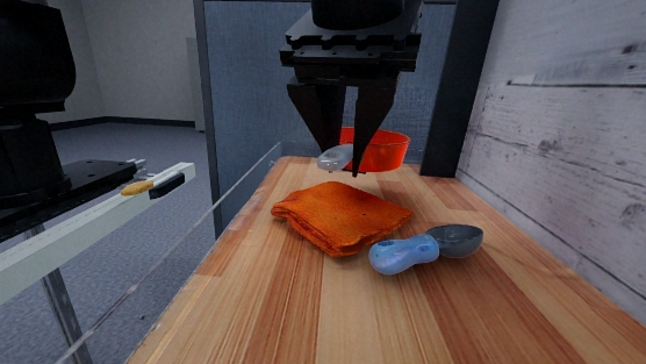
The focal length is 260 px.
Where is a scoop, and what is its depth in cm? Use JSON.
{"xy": [388, 254], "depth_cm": 15.7}
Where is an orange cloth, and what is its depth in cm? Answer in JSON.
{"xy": [313, 215], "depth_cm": 21.8}
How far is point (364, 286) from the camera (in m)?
0.157
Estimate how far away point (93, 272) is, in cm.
100.8
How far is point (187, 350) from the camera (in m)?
0.116
